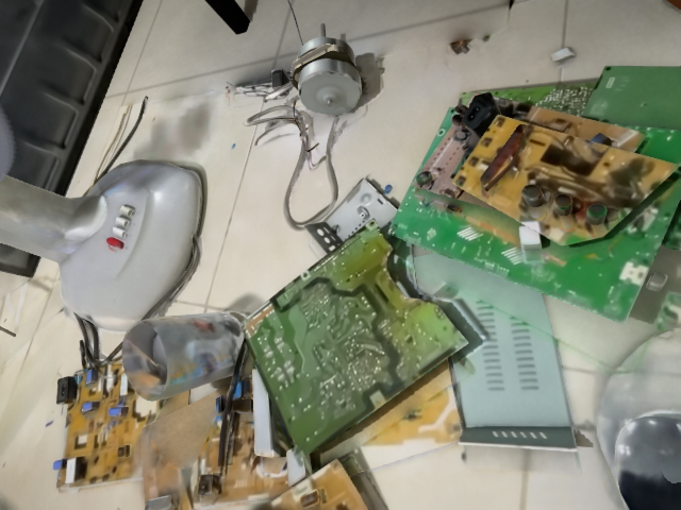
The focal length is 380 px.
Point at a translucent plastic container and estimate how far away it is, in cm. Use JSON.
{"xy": [171, 351], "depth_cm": 44.4}
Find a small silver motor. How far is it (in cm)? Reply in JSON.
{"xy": [318, 86], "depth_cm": 53.8}
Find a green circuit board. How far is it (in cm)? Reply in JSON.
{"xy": [333, 319], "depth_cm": 45.5}
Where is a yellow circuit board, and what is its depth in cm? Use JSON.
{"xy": [526, 180], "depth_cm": 35.9}
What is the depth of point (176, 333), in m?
0.462
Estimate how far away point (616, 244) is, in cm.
32.9
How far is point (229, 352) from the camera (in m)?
0.511
